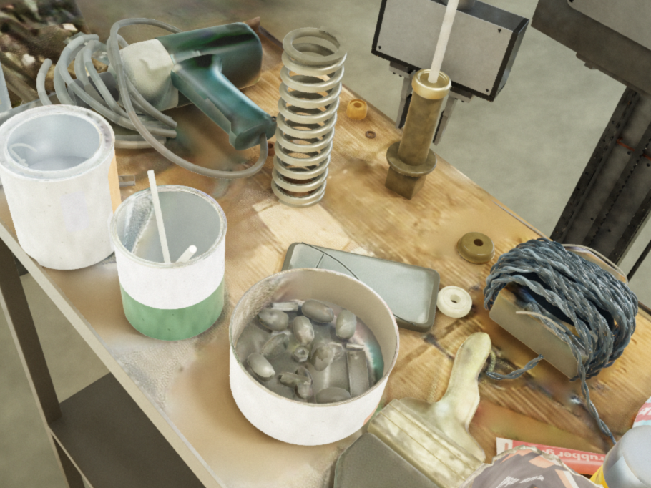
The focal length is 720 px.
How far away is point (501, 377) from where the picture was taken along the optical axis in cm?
70.1

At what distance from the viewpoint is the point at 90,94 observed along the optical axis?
0.851 metres

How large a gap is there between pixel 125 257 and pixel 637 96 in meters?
0.973

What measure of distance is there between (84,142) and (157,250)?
5.40 inches

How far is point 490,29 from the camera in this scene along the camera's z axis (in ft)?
2.485

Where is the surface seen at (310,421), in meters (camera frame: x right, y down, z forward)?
(-0.012, 0.149, 0.604)

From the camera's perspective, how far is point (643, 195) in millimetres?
1338

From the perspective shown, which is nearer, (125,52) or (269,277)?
(269,277)

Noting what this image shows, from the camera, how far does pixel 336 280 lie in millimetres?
689

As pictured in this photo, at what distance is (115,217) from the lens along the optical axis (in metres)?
0.645

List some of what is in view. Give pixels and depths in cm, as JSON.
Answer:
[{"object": "blue twisted cord", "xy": [544, 278], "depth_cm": 70.9}]

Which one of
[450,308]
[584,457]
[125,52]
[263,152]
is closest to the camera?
[584,457]

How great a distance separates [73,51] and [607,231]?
104.0 centimetres

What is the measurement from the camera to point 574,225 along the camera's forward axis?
148.5 centimetres

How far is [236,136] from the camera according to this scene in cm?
81.5

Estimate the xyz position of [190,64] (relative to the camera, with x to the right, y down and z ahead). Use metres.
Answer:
(-0.165, -0.219, 0.882)

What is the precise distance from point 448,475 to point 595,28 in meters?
0.630

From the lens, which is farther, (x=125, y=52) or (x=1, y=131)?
(x=125, y=52)
